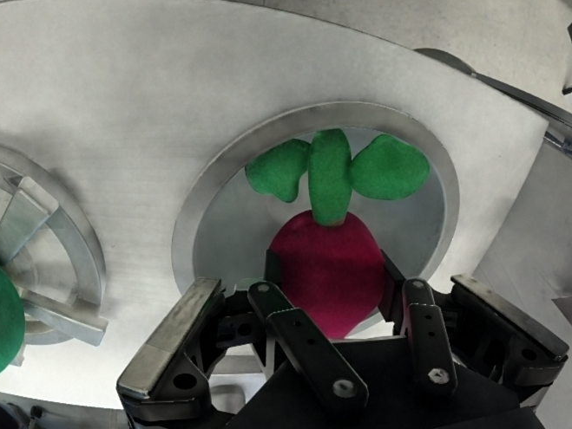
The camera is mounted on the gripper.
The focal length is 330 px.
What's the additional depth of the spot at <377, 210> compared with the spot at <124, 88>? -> by 11.6 cm
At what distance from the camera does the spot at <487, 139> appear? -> Looks like 15.8 cm.
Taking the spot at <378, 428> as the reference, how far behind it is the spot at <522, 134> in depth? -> Looks like 9.8 cm.
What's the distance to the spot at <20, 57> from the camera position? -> About 8.9 cm from the camera.
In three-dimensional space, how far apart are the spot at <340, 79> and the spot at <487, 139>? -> Straight line: 9.5 cm.
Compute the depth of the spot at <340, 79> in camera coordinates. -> About 12.6 cm from the camera.
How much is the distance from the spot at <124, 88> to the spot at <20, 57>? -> My estimate is 4.7 cm.
